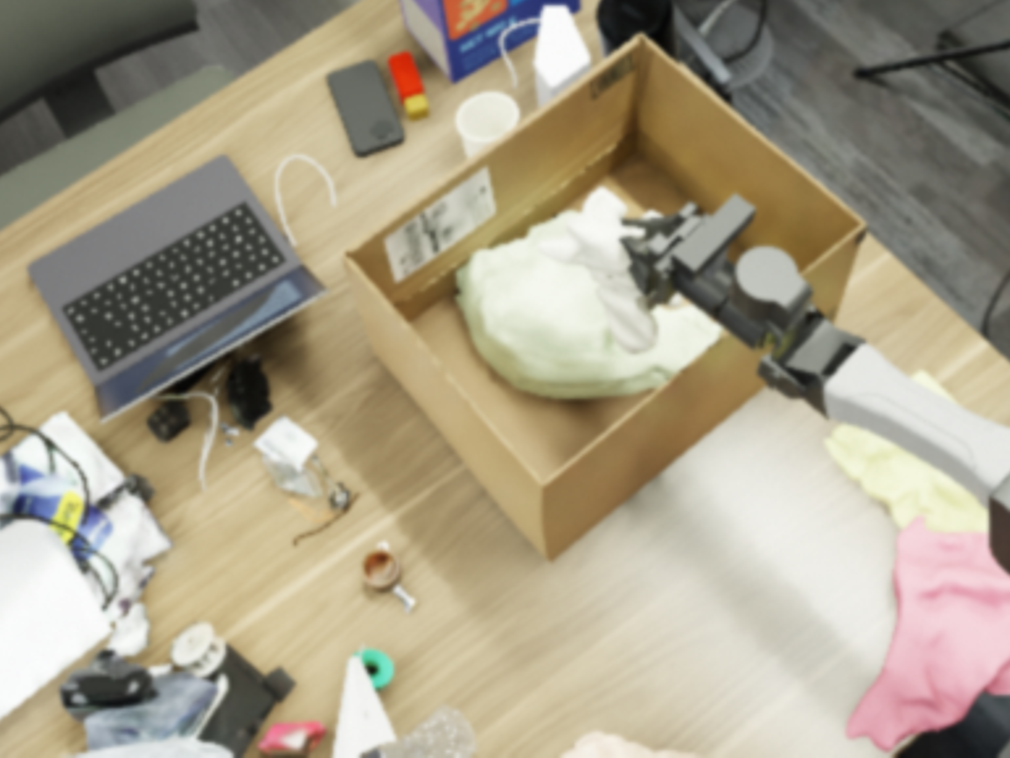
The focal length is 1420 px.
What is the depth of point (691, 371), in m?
1.501
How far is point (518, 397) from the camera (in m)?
1.760
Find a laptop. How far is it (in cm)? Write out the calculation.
Position in the image: (129, 295)
Edges: (68, 341), (275, 223)
Span in the image = √((275 - 68)² + (341 - 223)²) = 238 px
Real span ≈ 31.3 cm
Depth = focal length · real span / span in the image = 1420 · 31.3 / 238 = 186.7 cm
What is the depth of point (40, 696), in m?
1.655
